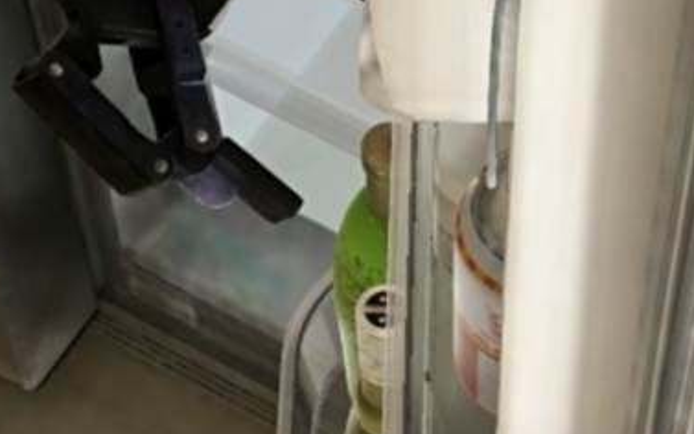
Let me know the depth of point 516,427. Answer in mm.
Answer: 788 mm.
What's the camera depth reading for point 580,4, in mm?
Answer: 600 mm.
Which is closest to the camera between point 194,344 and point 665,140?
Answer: Point 665,140.
